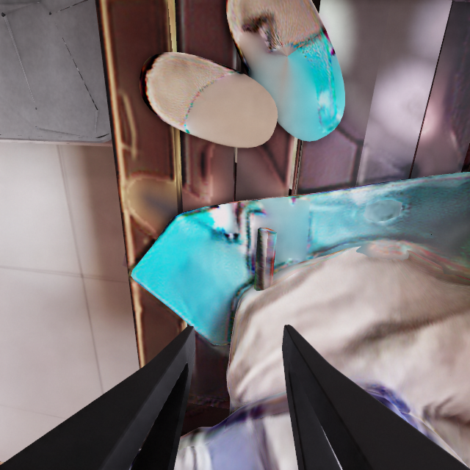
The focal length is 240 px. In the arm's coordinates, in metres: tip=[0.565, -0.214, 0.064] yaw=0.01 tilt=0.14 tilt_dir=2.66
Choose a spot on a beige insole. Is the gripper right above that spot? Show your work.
Beige insole: pixel (244, 103)
Spot straight below the gripper: (257, 244)
Gap right in the picture: about -0.015 m
Gap up in the picture: about 0.119 m
Picture right, in the arm's axes = (cos(yaw), sin(yaw)) = (cos(0.01), sin(0.01)) = (1.000, 0.010)
Picture up, in the arm's axes = (-sin(yaw), cos(yaw)) = (-0.010, 1.000)
Move = gap right * picture right + gap up * picture up = -0.015 * (1.000, 0.010) + 0.119 * (-0.010, 1.000) = (-0.016, 0.119) m
New position = tip + move = (0.565, -0.214) + (-0.016, 0.119) = (0.549, -0.095) m
Length of the move = sqrt((-0.016)^2 + 0.119^2) = 0.120 m
Lined up (within 0.02 m)? 0.120 >= 0.02, so no
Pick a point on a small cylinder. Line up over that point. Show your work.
Small cylinder: pixel (266, 250)
Spot straight below the gripper: (257, 244)
Gap right in the picture: about 0.009 m
Gap up in the picture: about -0.003 m
Picture right, in the arm's axes = (cos(yaw), sin(yaw)) = (cos(0.01), sin(0.01)) = (1.000, 0.010)
Picture up, in the arm's axes = (-sin(yaw), cos(yaw)) = (-0.010, 1.000)
Move = gap right * picture right + gap up * picture up = 0.009 * (1.000, 0.010) + (-0.003) * (-0.010, 1.000) = (0.009, -0.003) m
New position = tip + move = (0.565, -0.214) + (0.009, -0.003) = (0.574, -0.217) m
Length of the move = sqrt(0.009^2 + (-0.003)^2) = 0.009 m
Lined up already (within 0.02 m)? 0.009 < 0.02, so yes
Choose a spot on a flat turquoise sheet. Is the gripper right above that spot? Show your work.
Flat turquoise sheet: pixel (188, 247)
Spot straight below the gripper: (257, 244)
Gap right in the picture: about -0.068 m
Gap up in the picture: about -0.008 m
Picture right, in the arm's axes = (cos(yaw), sin(yaw)) = (cos(0.01), sin(0.01)) = (1.000, 0.010)
Picture up, in the arm's axes = (-sin(yaw), cos(yaw)) = (-0.010, 1.000)
Move = gap right * picture right + gap up * picture up = -0.068 * (1.000, 0.010) + (-0.008) * (-0.010, 1.000) = (-0.068, -0.009) m
New position = tip + move = (0.565, -0.214) + (-0.068, -0.009) = (0.497, -0.223) m
Length of the move = sqrt((-0.068)^2 + (-0.009)^2) = 0.069 m
Lined up (within 0.02 m)? 0.069 >= 0.02, so no
